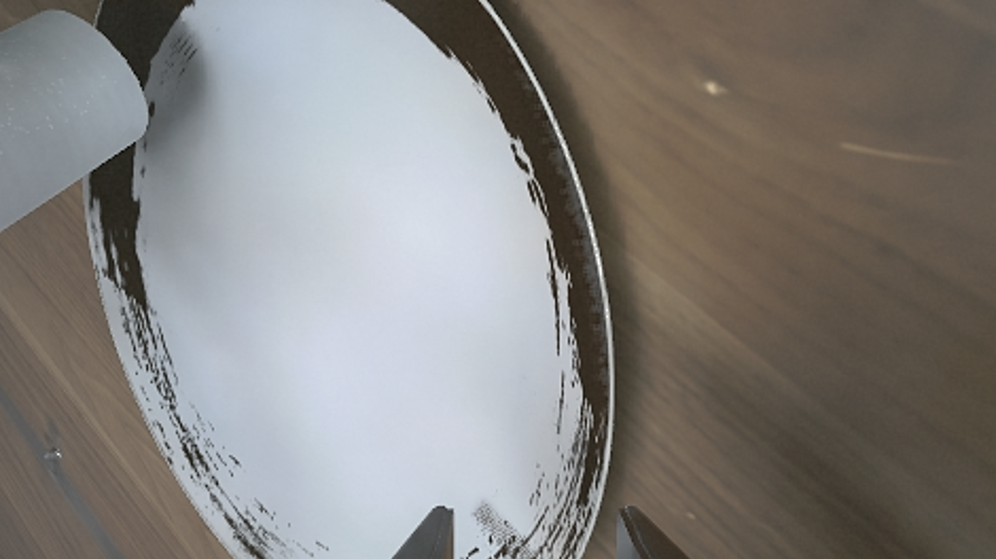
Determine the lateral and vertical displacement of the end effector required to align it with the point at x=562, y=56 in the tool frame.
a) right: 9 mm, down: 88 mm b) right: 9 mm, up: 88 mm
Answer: b
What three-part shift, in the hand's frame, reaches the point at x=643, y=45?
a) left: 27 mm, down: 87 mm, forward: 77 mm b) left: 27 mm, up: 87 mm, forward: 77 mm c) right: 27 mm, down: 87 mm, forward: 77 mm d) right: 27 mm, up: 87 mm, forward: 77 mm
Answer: d
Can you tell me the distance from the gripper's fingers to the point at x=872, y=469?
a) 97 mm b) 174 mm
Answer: a
